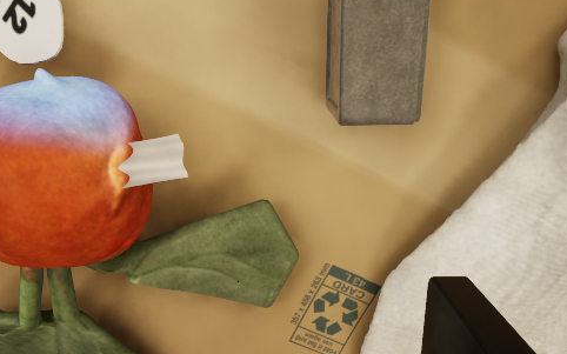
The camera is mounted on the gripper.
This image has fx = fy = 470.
Estimate how far from the lens the red-orange plush located at x=80, y=167 is. In meters, please. Number only.
Answer: 0.151
Pixel x=364, y=309 is how far from the red-orange plush located at x=80, y=167? In meters, please. Number only.
Answer: 0.162
how far away is pixel x=355, y=160 from the camera in this shot
In meters, please. Number only.
Answer: 0.223
Guess how far the gray rectangular block located at x=379, y=75 is from the lens. In meters, please. Number only.
Answer: 0.161
Report the depth value at pixel x=124, y=213. In meters, please. Number only.
Answer: 0.166
How far off is pixel x=391, y=298 from the gray rectangular block located at x=379, y=75? In meters, please. Number only.
Answer: 0.120
